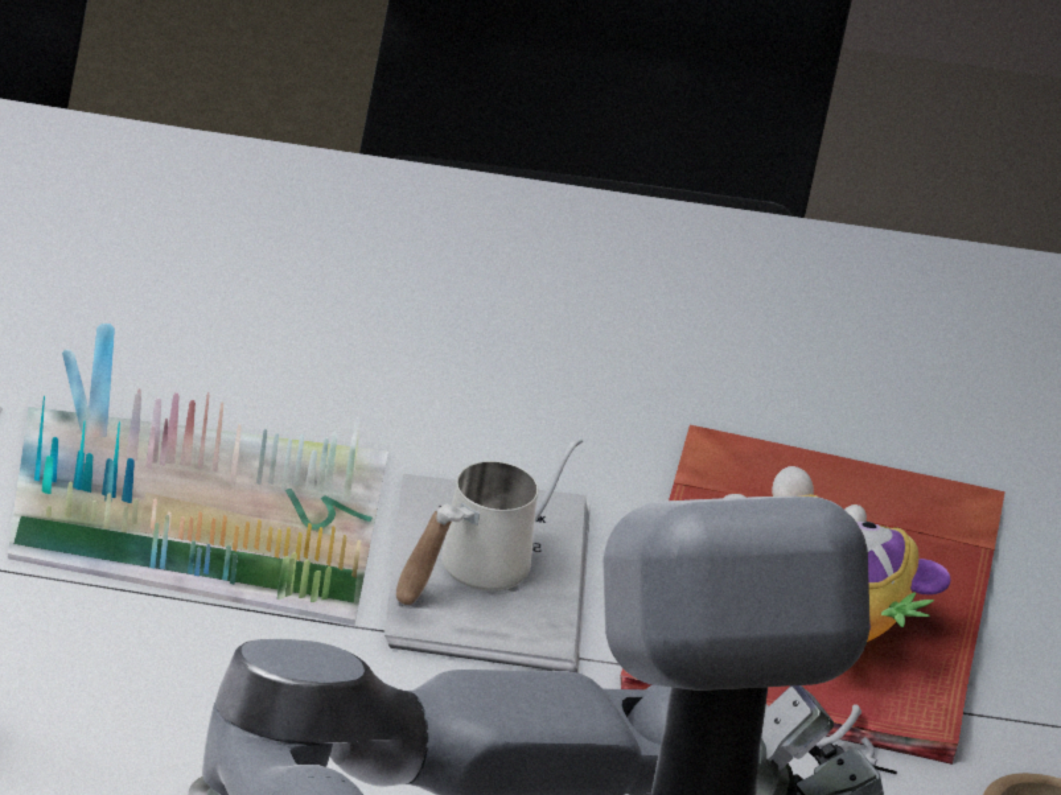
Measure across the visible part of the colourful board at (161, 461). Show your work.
Real size ~ 32.5 cm
Endpoints: (25, 435), (378, 503)
Apparent size = sqrt((378 - 25)**2 + (503 - 435)**2) = 359 px
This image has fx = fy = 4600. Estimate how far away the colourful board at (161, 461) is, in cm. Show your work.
Depth = focal length * real size / apparent size = 4600 * 32.5 / 359 = 416.4 cm
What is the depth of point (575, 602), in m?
4.034
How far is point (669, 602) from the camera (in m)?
2.874
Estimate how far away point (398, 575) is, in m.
4.040
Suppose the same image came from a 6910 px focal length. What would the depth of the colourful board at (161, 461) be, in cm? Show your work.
Depth = focal length * real size / apparent size = 6910 * 32.5 / 359 = 625.6 cm
